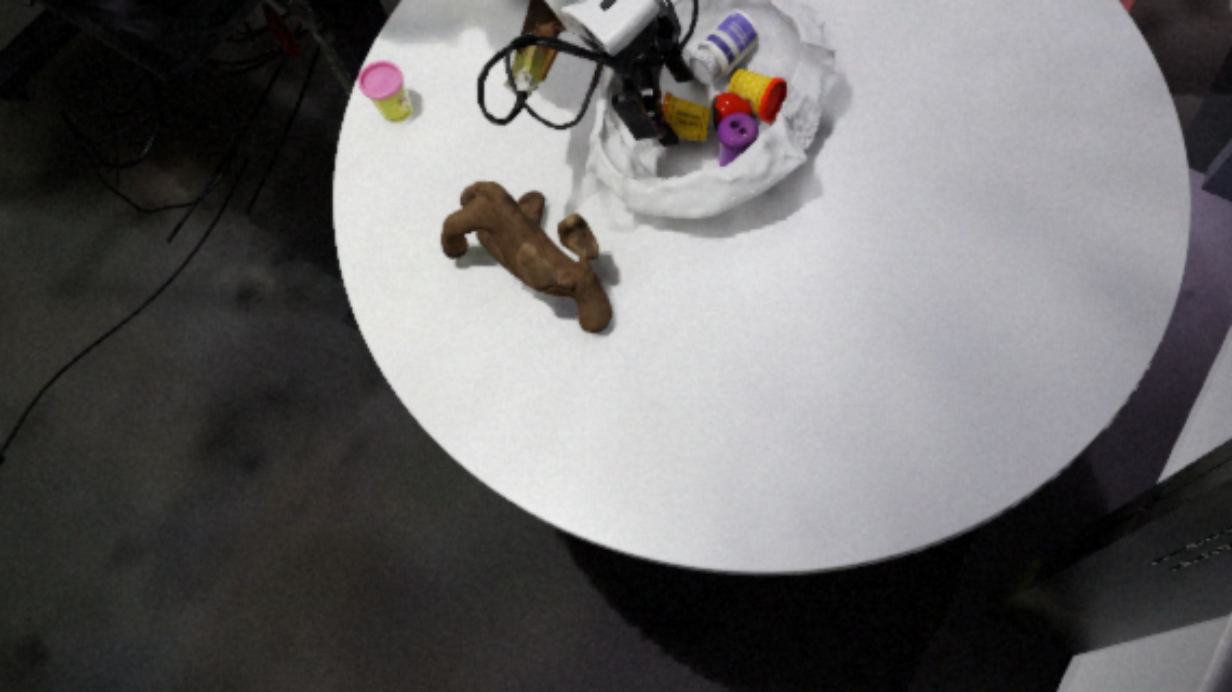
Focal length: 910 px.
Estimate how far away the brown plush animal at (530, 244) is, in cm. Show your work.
Actual span ≈ 16.5 cm
Edges: (460, 206), (600, 282)
Span in the image = sqrt((600 - 460)^2 + (282 - 206)^2) = 159 px
Depth = focal length * actual span / span in the image = 910 * 16.5 / 159 = 94.4 cm
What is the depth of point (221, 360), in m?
1.800
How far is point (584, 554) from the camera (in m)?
1.694
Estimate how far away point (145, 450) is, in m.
1.748
